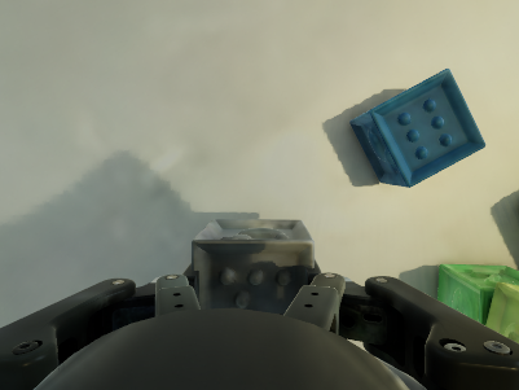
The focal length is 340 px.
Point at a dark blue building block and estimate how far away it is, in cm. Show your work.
Pixel: (435, 118)
Edges: (369, 159), (468, 106)
Apparent size = sqrt((468 - 369)^2 + (159 - 106)^2) = 112 px
True size ≈ 7.4 cm
Distance from the camera = focal length * true size / apparent size = 340 * 7.4 / 112 = 22.5 cm
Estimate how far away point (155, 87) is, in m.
0.26
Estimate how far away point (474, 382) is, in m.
0.08
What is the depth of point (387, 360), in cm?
11.7
